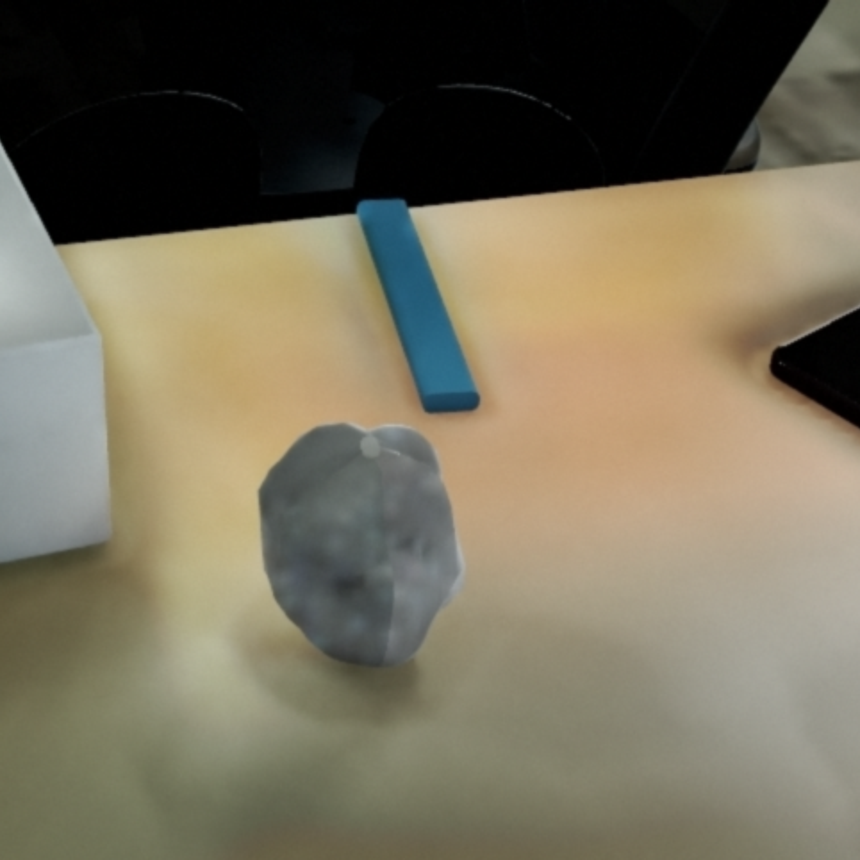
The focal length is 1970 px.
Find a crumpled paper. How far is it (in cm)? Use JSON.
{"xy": [341, 550], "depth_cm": 58.3}
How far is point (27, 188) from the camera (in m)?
0.930
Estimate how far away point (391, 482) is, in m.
0.585
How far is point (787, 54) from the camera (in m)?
0.931
